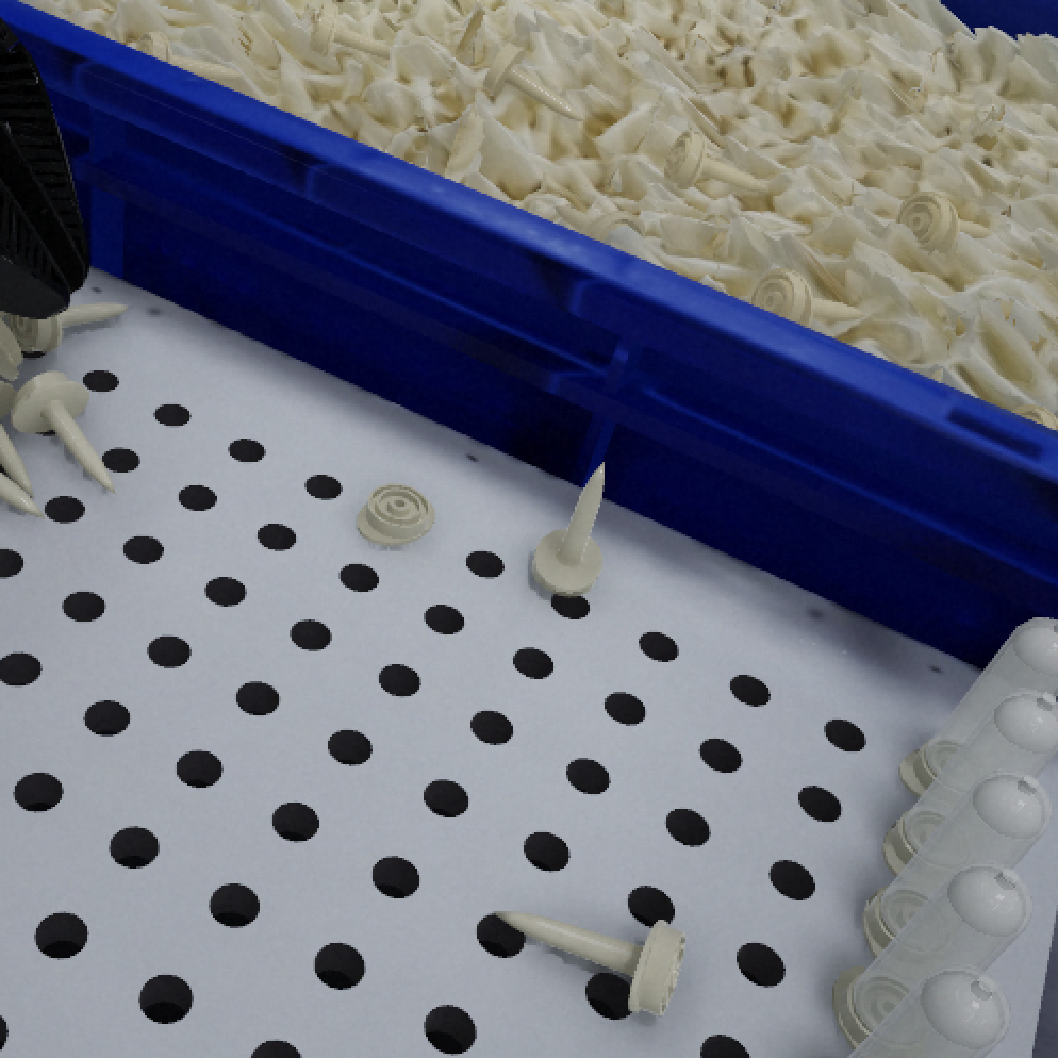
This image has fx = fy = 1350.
How wide is the cream spike cap at <377, 520>, for grasping purposes? (in centimeters) Answer: 1.8 cm
The cream spike cap at <377, 520> is how far from the camera? (in centimeters) Answer: 34.8 cm
Determine the distance from the cream plastic spike at <558, 554> to the cream spike cap at <377, 520>. (in centimeters) Answer: 4.7 cm
